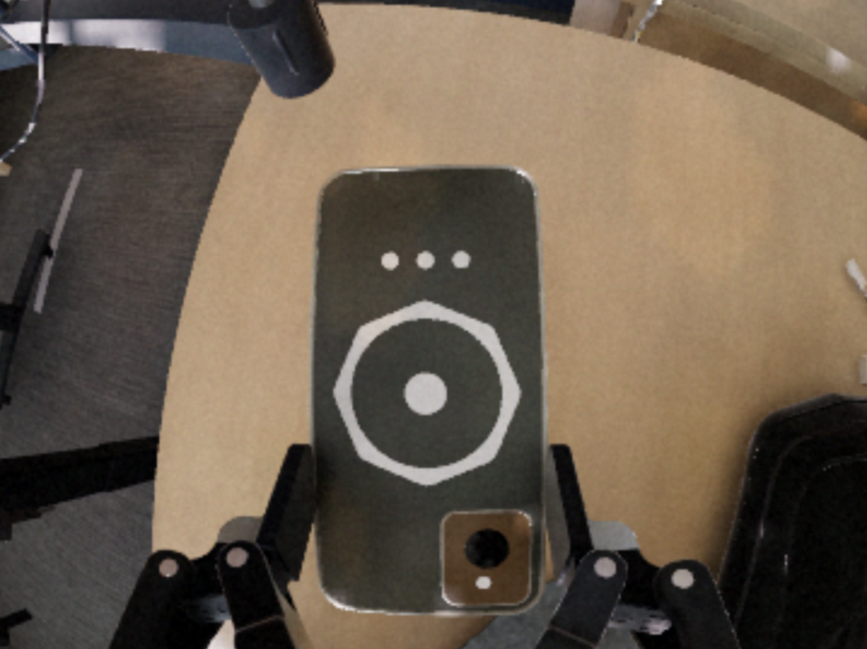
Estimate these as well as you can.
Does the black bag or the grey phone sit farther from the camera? The black bag
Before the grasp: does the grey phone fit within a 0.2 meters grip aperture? Yes
